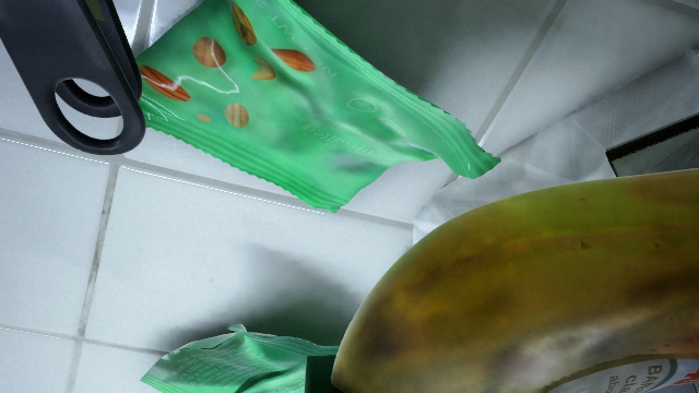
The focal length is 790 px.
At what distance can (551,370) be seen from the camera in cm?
12.2

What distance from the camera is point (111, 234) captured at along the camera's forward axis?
290 millimetres

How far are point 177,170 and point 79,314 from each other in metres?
0.097

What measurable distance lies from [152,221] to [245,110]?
0.236 ft

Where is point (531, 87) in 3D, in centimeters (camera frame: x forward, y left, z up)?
(24.5, -5.7, 3.4)

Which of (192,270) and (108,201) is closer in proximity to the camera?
(108,201)

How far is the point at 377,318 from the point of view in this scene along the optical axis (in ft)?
0.439

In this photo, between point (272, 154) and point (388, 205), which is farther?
point (388, 205)

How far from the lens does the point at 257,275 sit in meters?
0.309

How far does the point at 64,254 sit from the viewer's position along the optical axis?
298mm

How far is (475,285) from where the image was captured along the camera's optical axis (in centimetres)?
12.1

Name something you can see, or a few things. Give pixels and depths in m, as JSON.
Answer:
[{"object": "black measuring cup", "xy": [44, 34], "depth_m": 0.162}, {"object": "green wrapper", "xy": [285, 91], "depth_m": 0.225}]

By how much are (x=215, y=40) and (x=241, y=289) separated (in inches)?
4.87

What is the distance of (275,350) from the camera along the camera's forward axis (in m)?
0.305

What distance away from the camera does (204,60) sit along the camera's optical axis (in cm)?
22.7

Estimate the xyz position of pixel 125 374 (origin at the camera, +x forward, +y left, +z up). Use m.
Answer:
(0.359, 0.102, -0.082)

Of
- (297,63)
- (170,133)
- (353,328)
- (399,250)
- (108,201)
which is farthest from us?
(399,250)

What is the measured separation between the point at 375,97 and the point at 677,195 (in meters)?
0.104
